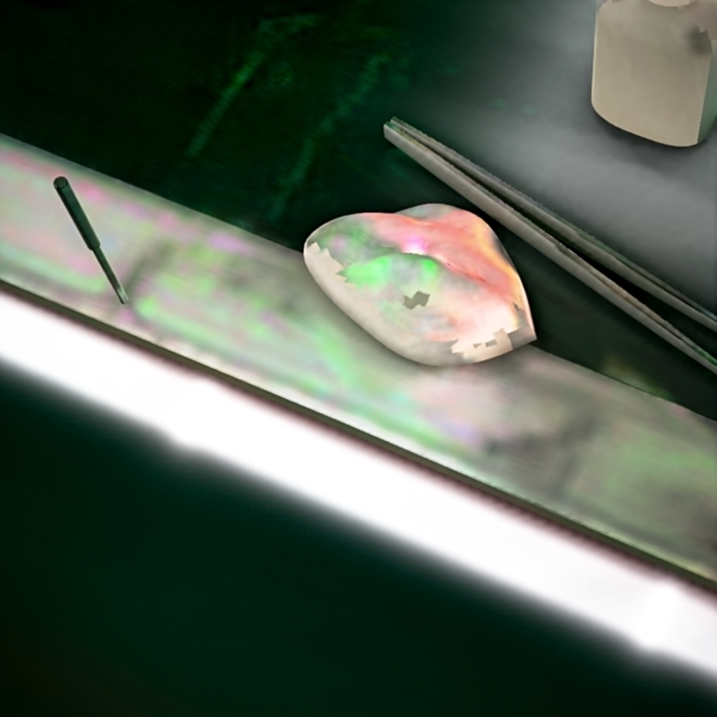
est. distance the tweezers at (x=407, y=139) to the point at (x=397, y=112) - 2cm
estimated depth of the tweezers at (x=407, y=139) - 44cm
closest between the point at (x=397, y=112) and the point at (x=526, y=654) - the point at (x=526, y=654)
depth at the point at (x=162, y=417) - 43cm
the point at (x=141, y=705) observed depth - 40cm
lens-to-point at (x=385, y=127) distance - 44cm
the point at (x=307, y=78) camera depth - 46cm
